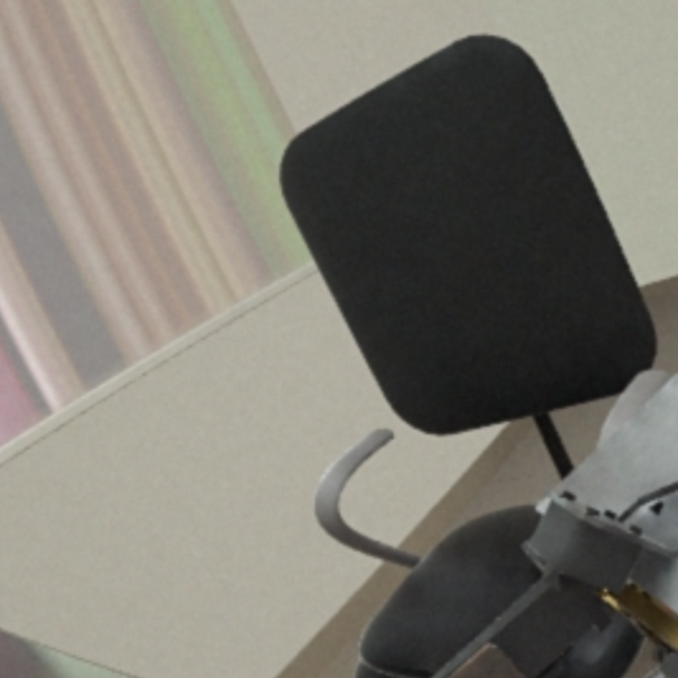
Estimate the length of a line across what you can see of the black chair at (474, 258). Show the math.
Physical size ≈ 53.1 cm
Edge pixels: (383, 81), (552, 410)
Apparent size = √((552 - 383)² + (410 - 81)²) = 370 px
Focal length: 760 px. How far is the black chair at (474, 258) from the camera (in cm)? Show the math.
Depth = focal length × physical size / apparent size = 760 × 53.1 / 370 = 109.1 cm
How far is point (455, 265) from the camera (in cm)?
105.3
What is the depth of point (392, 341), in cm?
116.7
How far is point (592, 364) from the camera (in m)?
1.030
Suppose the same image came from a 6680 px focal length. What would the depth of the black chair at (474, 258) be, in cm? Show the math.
Depth = focal length × physical size / apparent size = 6680 × 53.1 / 370 = 958.7 cm
